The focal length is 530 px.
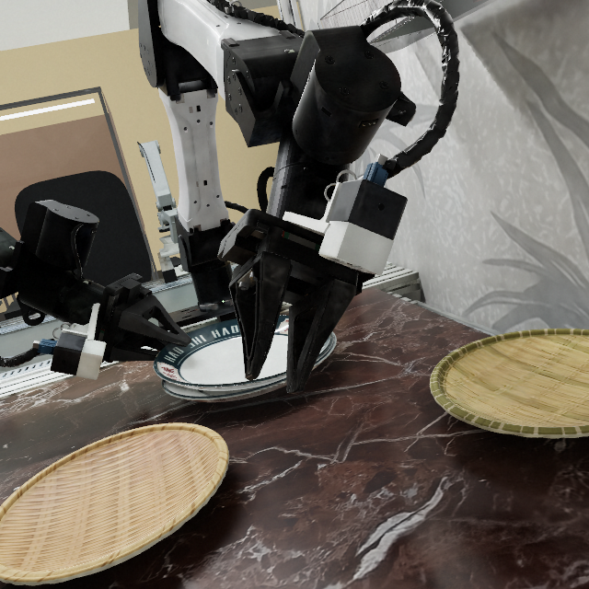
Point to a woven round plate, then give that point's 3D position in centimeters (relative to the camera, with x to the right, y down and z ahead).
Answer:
[107, 504], at (-14.1, 15.9, 39.8)

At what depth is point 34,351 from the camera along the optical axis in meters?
0.544

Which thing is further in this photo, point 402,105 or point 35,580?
point 402,105

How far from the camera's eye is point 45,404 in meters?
0.662

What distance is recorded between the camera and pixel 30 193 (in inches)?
84.07

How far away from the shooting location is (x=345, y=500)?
35.4cm

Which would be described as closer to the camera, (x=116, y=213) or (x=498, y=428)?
(x=498, y=428)

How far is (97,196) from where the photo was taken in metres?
2.222

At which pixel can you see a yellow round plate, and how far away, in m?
(513, 378), 0.443 m

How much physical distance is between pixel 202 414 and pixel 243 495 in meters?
0.160

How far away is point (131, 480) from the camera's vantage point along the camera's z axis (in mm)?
423

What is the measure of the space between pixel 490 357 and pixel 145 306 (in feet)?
1.242

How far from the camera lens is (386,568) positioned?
29.1 cm

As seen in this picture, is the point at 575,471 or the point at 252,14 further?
the point at 252,14

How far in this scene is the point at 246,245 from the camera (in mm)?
383

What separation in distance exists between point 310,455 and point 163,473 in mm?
118

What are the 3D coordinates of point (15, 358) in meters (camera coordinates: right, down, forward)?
(-0.288, 0.066, 0.544)

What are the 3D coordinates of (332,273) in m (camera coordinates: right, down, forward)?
(0.026, -0.014, 0.356)

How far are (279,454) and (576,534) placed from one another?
0.219 metres
